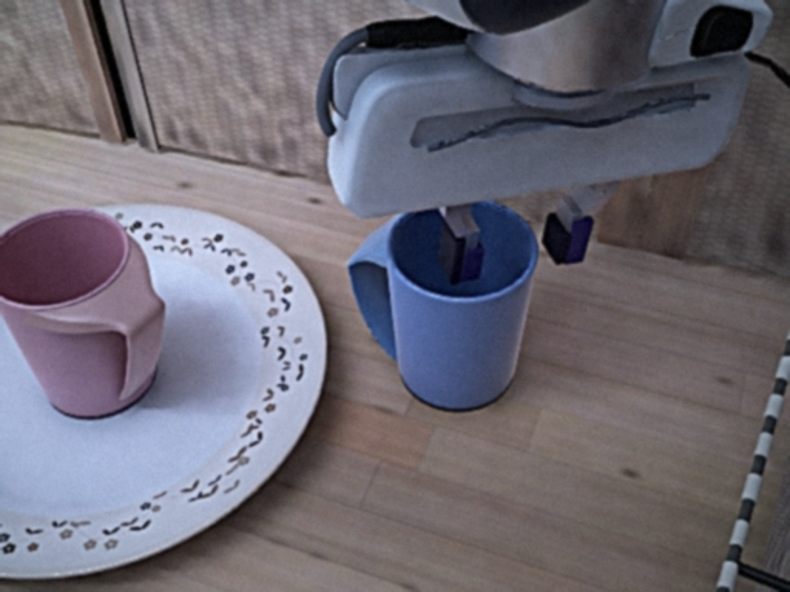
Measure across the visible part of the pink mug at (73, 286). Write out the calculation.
Physical span ≈ 11.9 cm
Endpoints: (37, 214), (133, 405)
Apparent span = √((133 − 37)² + (405 − 214)²) = 214 px
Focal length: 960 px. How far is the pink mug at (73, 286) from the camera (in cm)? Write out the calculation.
Distance = focal length × physical span ÷ apparent span = 960 × 11.9 ÷ 214 = 53.4 cm
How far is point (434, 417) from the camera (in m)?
0.549
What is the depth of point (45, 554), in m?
0.470
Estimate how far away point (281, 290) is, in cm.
59.1
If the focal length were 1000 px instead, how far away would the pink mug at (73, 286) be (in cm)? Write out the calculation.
Distance = focal length × physical span ÷ apparent span = 1000 × 11.9 ÷ 214 = 55.6 cm
